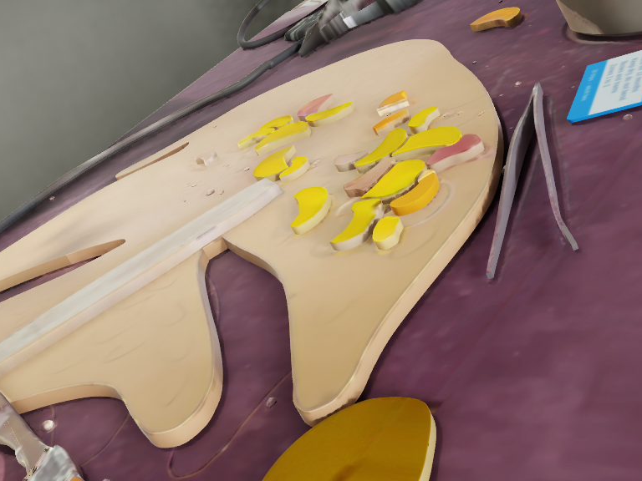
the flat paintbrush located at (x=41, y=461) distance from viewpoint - 277 millimetres
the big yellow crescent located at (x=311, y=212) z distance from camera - 342 millimetres
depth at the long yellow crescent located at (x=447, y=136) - 345 millimetres
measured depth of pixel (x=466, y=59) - 451 millimetres
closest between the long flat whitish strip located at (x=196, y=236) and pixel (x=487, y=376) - Pixel (x=487, y=376)
